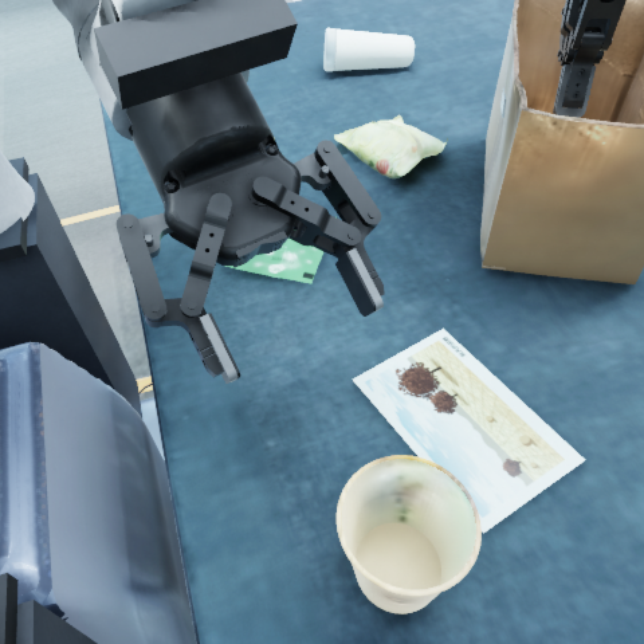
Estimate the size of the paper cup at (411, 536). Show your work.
Real span: about 7.2 cm
Edges: (364, 465), (446, 588)
Apparent span = sqrt((446 - 364)^2 + (588 - 465)^2) = 148 px
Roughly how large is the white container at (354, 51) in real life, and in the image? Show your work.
Real span: about 10.6 cm
Edges: (336, 50), (414, 50)
Apparent span = 414 - 336 = 78 px
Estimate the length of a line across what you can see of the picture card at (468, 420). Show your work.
Real span: about 14.0 cm
Edges: (407, 348), (533, 496)
Apparent span = sqrt((533 - 407)^2 + (496 - 348)^2) = 194 px
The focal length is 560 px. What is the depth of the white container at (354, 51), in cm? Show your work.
Distance = focal length * real span / apparent span = 560 * 10.6 / 78 = 76.1 cm
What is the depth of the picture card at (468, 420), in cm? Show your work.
Distance = focal length * real span / apparent span = 560 * 14.0 / 194 = 40.4 cm
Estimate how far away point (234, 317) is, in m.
0.49
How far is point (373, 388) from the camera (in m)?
0.43
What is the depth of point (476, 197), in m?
0.58
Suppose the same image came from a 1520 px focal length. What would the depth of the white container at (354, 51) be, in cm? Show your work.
Distance = focal length * real span / apparent span = 1520 * 10.6 / 78 = 206.6 cm
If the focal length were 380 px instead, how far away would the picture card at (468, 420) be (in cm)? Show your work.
Distance = focal length * real span / apparent span = 380 * 14.0 / 194 = 27.4 cm
